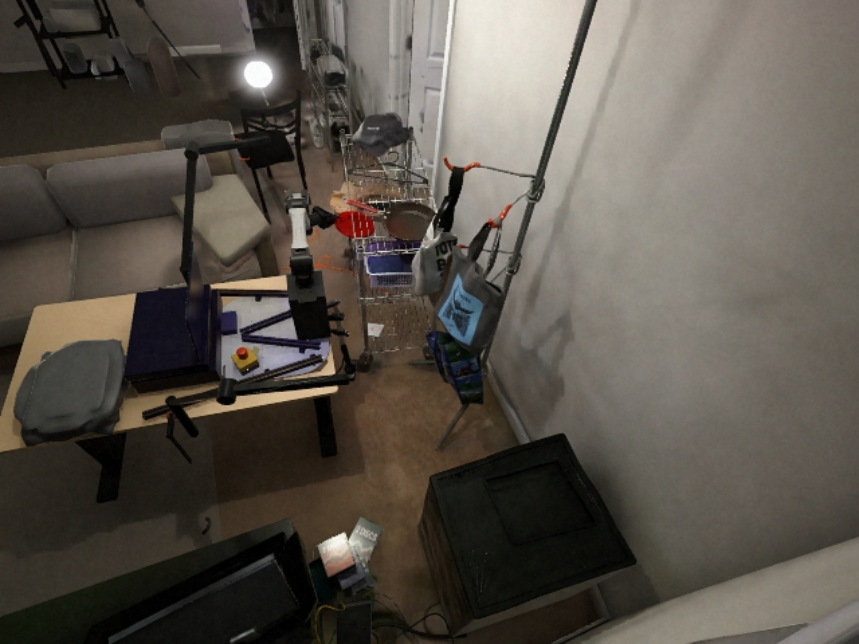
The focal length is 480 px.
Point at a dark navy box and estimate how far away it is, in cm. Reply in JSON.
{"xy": [163, 321], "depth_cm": 189.5}
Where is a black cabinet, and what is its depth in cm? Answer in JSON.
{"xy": [501, 564], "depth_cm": 158.6}
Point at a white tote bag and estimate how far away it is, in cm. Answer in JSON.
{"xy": [431, 255], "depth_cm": 176.2}
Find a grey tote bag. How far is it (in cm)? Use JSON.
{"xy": [459, 309], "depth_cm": 176.1}
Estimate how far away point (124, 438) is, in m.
2.378
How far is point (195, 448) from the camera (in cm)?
244.4
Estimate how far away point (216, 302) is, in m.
2.029
